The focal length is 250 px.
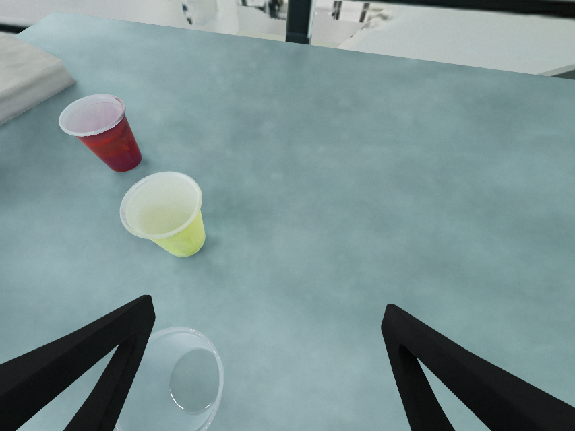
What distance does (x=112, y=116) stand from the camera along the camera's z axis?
316 millimetres

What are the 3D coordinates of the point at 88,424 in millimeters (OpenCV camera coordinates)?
(-63, 65, 73)

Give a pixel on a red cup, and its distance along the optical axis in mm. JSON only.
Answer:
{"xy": [117, 147], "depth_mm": 297}

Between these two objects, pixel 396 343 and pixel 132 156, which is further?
pixel 132 156

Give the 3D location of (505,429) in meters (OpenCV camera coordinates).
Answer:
(0.045, 0.045, 0.057)

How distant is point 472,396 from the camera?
0.065m

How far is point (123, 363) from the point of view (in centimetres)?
8.5

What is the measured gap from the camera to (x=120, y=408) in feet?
0.272

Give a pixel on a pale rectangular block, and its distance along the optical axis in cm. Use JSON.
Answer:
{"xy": [23, 76], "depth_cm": 37.2}

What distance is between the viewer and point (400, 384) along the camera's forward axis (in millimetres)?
95

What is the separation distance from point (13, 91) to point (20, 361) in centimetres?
54.4

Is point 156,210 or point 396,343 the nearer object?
point 396,343

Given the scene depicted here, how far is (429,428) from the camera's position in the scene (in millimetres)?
82

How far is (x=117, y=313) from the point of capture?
8.1 centimetres

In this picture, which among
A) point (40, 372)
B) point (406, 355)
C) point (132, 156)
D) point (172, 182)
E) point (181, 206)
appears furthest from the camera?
point (132, 156)

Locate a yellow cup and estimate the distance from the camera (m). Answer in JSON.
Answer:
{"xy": [177, 229], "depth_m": 0.209}

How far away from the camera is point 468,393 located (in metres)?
0.066

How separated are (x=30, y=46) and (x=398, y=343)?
0.703 m

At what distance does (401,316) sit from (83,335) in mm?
104

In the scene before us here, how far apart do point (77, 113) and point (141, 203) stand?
0.170m
